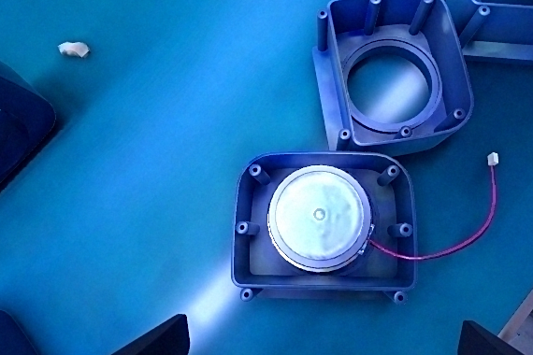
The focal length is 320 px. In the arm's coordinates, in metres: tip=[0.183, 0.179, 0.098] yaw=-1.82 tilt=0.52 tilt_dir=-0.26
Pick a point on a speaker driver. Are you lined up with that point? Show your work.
Speaker driver: at (319, 221)
Going straight down, the gripper lands at: (321, 297)
Offset right in the picture: about -0.002 m
Offset up in the picture: about 0.038 m
Picture right, in the arm's axes = (cos(yaw), sin(yaw)) = (cos(-1.82), sin(-1.82)) = (-0.247, -0.969)
Picture up, in the arm's axes = (-sin(yaw), cos(yaw)) = (0.969, -0.247)
Move = offset right * picture right + offset up * picture up = -0.002 * (-0.247, -0.969) + 0.038 * (0.969, -0.247) = (0.037, -0.007) m
New position = tip + move = (0.183, 0.179) + (0.037, -0.007) = (0.220, 0.172) m
Distance to move = sqrt(0.037^2 + (-0.007)^2) = 0.038 m
Lined up (within 0.02 m)? 0.038 >= 0.02, so no
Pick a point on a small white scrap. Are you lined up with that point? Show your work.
Small white scrap: at (72, 49)
Going straight down, the gripper lands at: (321, 297)
Offset right in the picture: about -0.158 m
Offset up in the picture: about 0.137 m
Picture right, in the arm's axes = (cos(yaw), sin(yaw)) = (cos(-1.82), sin(-1.82)) = (-0.247, -0.969)
Picture up, in the arm's axes = (-sin(yaw), cos(yaw)) = (0.969, -0.247)
Move = offset right * picture right + offset up * picture up = -0.158 * (-0.247, -0.969) + 0.137 * (0.969, -0.247) = (0.172, 0.119) m
New position = tip + move = (0.183, 0.179) + (0.172, 0.119) = (0.355, 0.298) m
Distance to move = sqrt(0.172^2 + 0.119^2) = 0.209 m
Lined up (within 0.02 m)? 0.209 >= 0.02, so no
